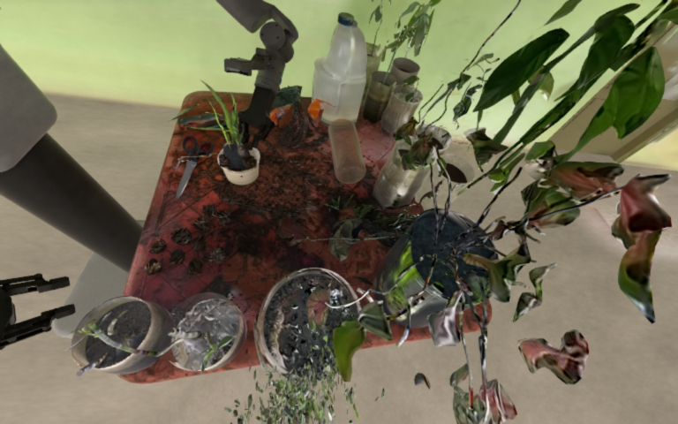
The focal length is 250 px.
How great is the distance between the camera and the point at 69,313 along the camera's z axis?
0.352 m

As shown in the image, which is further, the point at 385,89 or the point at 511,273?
the point at 385,89

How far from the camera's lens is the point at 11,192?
46.2 cm

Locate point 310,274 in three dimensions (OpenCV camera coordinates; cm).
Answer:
(-5.3, 11.5, 45.4)

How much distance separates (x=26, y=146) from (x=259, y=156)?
393 millimetres

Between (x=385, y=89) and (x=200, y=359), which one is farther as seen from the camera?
(x=385, y=89)

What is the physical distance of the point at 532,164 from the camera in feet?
1.381

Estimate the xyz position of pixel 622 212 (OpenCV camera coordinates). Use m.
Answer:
(0.202, 0.000, 0.175)

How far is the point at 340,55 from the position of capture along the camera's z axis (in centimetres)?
66.5

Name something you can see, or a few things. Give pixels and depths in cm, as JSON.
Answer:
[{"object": "leafy potted plant", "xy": [602, 56], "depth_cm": 26.7}, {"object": "clear plastic container", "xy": [338, 130], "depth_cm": 72.4}, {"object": "cut plastic bottle planter", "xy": [193, 324], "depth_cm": 40.5}, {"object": "small white plastic tub", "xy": [230, 174], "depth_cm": 61.3}]

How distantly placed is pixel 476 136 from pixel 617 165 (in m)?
0.166

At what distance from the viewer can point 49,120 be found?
45.5 centimetres

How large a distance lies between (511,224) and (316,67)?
68.5 centimetres

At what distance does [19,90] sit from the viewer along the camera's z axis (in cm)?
40.4

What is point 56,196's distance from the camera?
50.8 cm

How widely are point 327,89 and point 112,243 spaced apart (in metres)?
0.743

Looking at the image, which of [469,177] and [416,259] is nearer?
[416,259]

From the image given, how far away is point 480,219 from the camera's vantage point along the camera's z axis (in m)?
0.375
